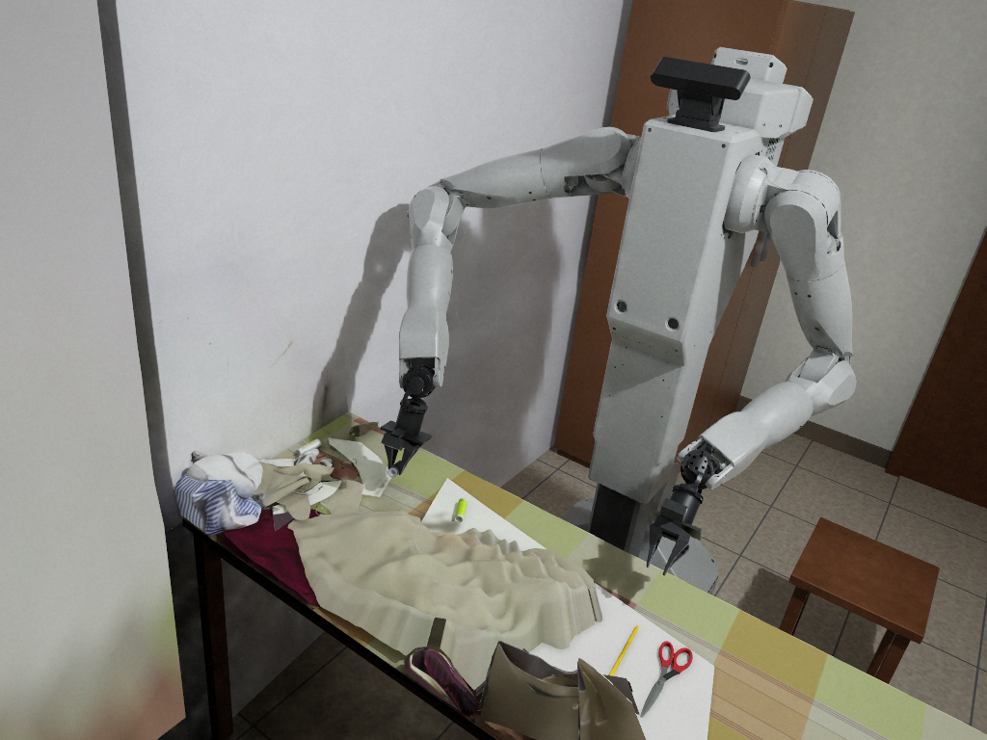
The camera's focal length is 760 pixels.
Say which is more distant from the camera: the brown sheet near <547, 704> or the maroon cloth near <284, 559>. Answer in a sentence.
I'd go with the maroon cloth.
